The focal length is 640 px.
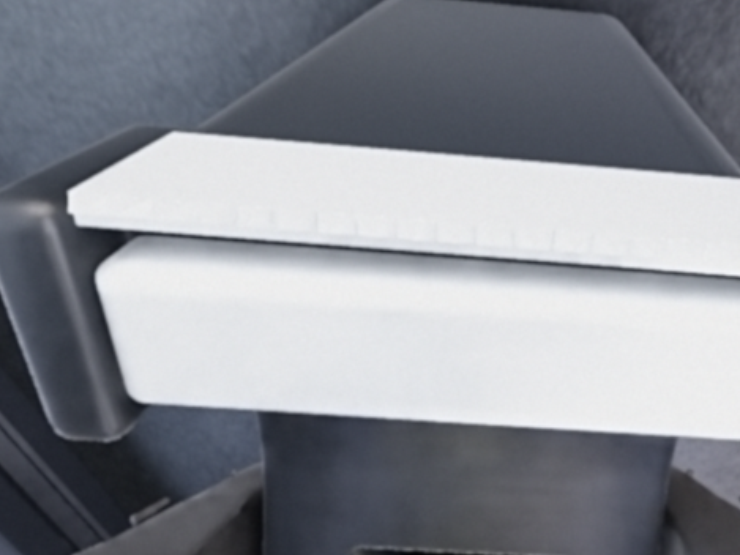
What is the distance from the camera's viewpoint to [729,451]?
0.104 m

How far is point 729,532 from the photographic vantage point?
0.059m

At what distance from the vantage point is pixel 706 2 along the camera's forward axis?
74mm

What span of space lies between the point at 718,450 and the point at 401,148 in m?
0.104

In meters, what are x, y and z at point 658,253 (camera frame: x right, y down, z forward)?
(0.010, -0.001, 0.020)

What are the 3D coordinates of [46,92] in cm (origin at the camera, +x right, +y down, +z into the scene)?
(-4.2, -2.5, 10.3)

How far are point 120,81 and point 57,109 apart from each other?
1.1 cm

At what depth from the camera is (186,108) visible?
99mm

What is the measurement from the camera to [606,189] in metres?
0.025

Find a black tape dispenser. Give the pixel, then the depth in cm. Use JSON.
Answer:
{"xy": [434, 305], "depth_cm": 2.4}

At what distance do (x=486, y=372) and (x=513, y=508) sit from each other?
47mm

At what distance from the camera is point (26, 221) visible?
25 millimetres

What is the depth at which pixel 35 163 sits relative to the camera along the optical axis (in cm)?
10.9

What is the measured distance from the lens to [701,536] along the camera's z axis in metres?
0.059
